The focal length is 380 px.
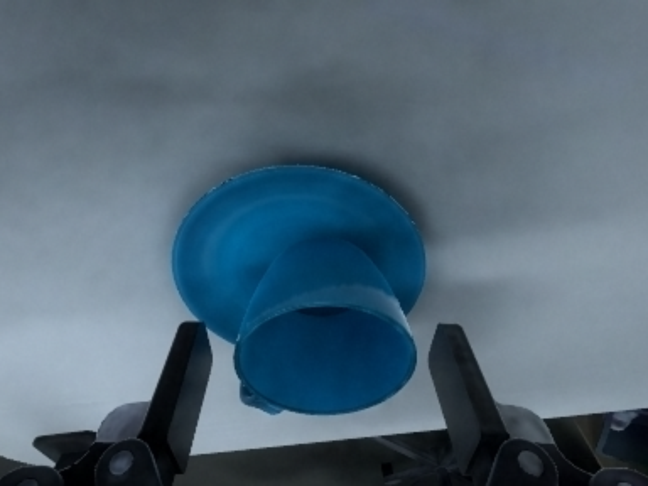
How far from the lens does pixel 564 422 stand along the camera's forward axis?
152.1 cm

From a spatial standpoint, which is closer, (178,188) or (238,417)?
(178,188)

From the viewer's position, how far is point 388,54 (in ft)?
0.361

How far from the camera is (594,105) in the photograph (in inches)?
4.76

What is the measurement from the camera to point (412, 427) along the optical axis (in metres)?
0.237

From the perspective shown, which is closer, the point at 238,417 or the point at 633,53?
the point at 633,53

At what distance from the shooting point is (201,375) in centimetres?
11.7

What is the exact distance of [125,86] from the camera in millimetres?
113

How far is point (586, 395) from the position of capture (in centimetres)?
21.9

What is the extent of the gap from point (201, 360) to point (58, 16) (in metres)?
0.107

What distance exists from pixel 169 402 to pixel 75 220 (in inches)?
3.44

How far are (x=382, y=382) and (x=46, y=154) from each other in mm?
140

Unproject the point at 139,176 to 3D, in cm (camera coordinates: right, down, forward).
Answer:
(-6.5, -2.4, 13.0)

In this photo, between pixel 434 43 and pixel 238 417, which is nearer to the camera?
pixel 434 43

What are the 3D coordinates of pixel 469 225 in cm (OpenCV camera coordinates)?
(5.6, -0.7, 14.7)

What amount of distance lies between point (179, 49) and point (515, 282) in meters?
0.155

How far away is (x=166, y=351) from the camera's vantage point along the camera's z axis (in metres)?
0.189
